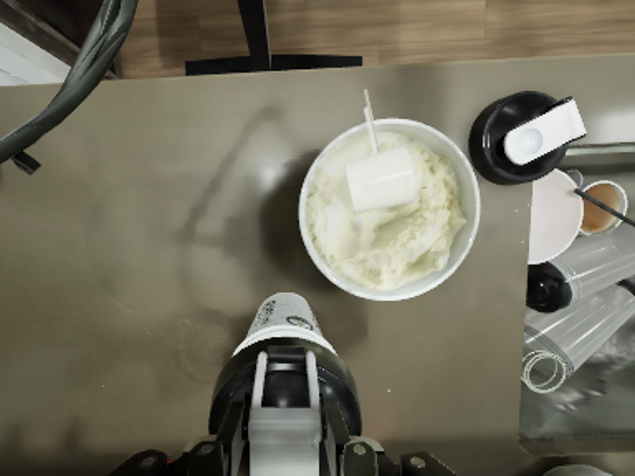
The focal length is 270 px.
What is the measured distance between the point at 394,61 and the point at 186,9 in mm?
918

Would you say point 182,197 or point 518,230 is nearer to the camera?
point 182,197

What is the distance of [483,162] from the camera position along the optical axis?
31.3 centimetres

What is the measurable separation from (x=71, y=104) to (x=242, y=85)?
8.94 inches

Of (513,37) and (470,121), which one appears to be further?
(513,37)

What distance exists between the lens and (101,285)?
292 millimetres

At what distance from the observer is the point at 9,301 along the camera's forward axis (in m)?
0.281

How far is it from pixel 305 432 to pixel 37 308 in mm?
370

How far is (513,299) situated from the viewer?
1.162ft

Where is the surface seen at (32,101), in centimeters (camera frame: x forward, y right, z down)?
(26.0, -31.7, -15.1)

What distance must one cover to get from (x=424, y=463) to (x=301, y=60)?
1216 mm

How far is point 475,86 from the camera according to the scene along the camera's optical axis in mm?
317

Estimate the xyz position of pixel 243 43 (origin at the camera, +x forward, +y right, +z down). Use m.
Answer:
(1.121, -0.327, -0.835)

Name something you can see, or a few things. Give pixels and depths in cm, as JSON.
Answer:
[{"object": "bottle lid", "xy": [513, 138], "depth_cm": 27.9}, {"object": "white scoop", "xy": [389, 180], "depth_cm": 21.0}, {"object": "white bowl", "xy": [381, 126], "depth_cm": 24.6}, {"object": "clear cylindrical container", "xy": [569, 281], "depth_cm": 46.7}]

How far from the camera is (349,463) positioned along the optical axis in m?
0.092

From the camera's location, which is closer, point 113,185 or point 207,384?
point 113,185

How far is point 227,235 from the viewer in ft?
0.995

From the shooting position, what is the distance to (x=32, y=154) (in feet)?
0.872
